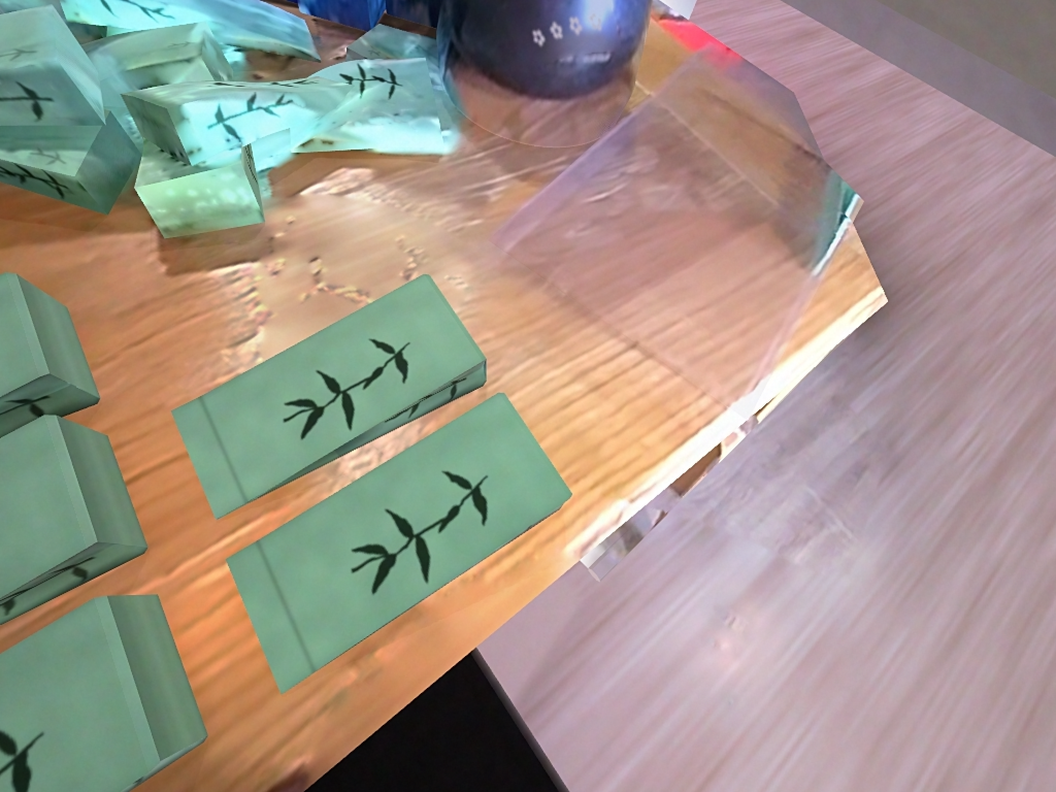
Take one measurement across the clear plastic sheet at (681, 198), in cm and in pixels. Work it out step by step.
Physical span ≈ 18.9 cm
Opposite edges: (597, 140), (815, 291)
Apparent span = √((815 − 597)² + (291 − 140)²) = 265 px
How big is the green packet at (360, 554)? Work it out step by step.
Physical span ≈ 13.3 cm
Opposite edges: (253, 626), (535, 439)
Apparent span = √((535 − 253)² + (626 − 439)²) = 338 px
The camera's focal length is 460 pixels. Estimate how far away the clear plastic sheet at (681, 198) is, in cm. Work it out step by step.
Depth = focal length × physical span ÷ apparent span = 460 × 18.9 ÷ 265 = 32.8 cm
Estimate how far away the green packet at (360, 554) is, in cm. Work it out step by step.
Depth = focal length × physical span ÷ apparent span = 460 × 13.3 ÷ 338 = 18.1 cm
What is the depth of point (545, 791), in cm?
52.9
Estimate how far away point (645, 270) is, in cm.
29.5
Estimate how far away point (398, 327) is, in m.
0.222
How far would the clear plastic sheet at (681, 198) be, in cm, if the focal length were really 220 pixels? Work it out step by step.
Depth = focal length × physical span ÷ apparent span = 220 × 18.9 ÷ 265 = 15.7 cm
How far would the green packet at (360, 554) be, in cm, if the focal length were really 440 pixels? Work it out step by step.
Depth = focal length × physical span ÷ apparent span = 440 × 13.3 ÷ 338 = 17.3 cm
